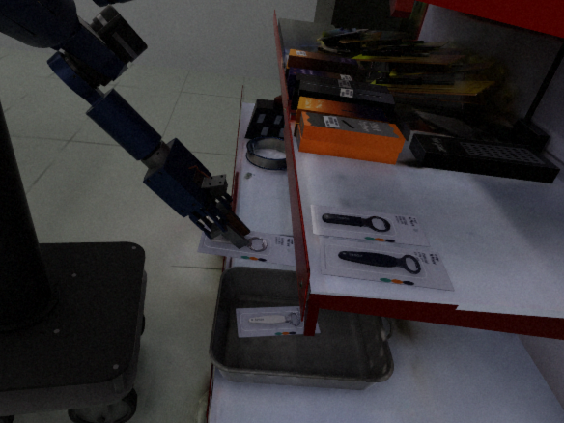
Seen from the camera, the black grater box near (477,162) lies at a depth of 740 millimeters.
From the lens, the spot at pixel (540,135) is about 808 millimeters away.
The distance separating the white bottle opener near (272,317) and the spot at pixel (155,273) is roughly 1061 millimeters.
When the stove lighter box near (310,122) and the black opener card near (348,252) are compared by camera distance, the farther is the stove lighter box.
